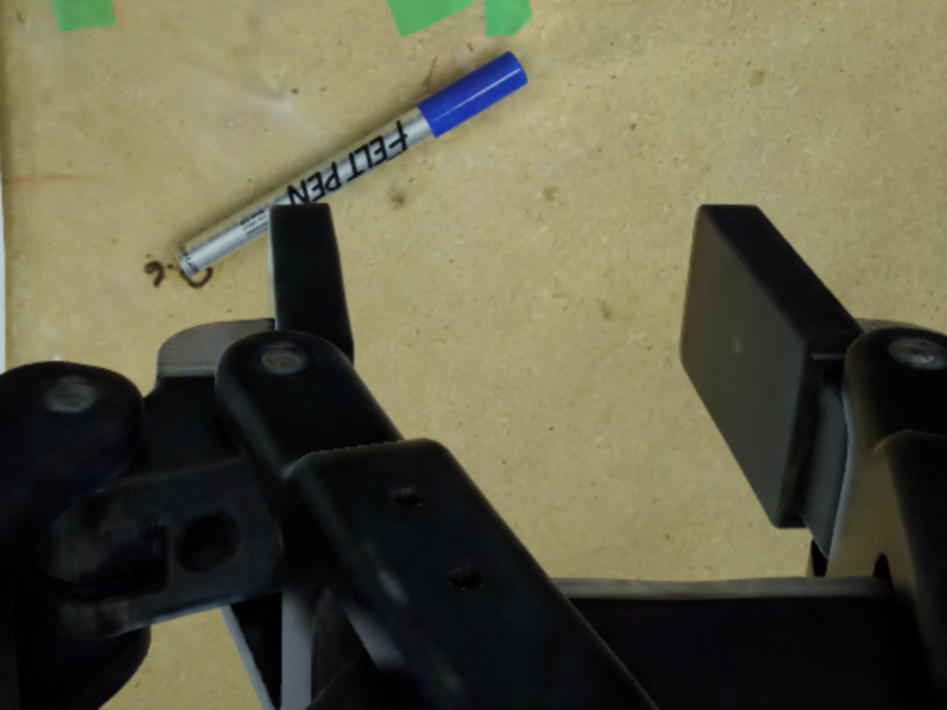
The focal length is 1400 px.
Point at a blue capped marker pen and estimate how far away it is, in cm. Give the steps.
Position in the image: (365, 157)
Endpoints: (179, 264), (426, 120)
Span in pixels = sqrt((426 - 179)^2 + (264 - 120)^2) = 286 px
Physical span: about 11.8 cm
Depth = focal length * physical span / span in pixels = 1400 * 11.8 / 286 = 57.8 cm
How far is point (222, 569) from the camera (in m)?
0.123
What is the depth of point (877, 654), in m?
0.091
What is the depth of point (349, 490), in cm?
9.7
